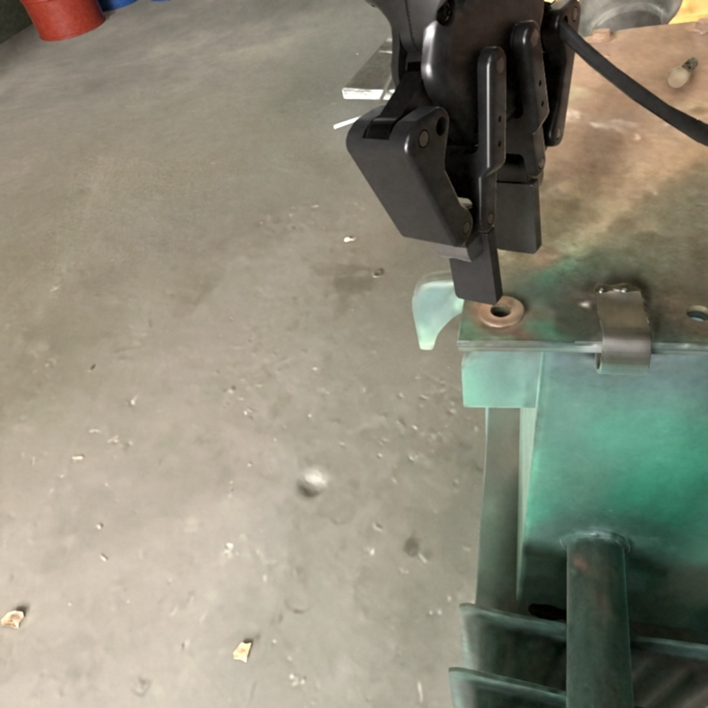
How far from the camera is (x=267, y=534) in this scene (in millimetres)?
1364

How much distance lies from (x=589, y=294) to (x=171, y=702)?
1.241m

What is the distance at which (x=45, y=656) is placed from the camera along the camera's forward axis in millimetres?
1254

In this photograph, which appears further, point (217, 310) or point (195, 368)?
point (217, 310)

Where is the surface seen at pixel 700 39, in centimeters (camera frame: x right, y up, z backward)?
(31.3, 28.4, -50.3)

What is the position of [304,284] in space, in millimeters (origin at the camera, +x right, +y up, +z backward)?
(-176, 248, -1989)

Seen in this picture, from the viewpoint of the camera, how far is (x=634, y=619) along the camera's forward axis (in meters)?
0.626

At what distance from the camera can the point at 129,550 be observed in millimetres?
1397

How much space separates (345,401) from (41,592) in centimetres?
89.3

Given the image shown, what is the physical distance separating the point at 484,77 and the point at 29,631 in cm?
155.2

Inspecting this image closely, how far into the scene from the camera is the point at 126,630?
4.147ft

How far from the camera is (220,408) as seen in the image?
5.457 feet

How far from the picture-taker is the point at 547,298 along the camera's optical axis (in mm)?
296

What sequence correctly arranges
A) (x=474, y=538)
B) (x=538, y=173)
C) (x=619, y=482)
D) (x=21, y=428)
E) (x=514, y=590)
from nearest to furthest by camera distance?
(x=538, y=173)
(x=619, y=482)
(x=514, y=590)
(x=474, y=538)
(x=21, y=428)

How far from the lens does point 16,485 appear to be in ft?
5.226

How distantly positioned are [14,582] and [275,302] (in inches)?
43.09

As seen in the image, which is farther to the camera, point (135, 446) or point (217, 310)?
point (217, 310)

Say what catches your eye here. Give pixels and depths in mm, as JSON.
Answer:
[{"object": "grey clip", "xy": [629, 318], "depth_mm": 269}, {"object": "bolt", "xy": [676, 74], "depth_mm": 432}]
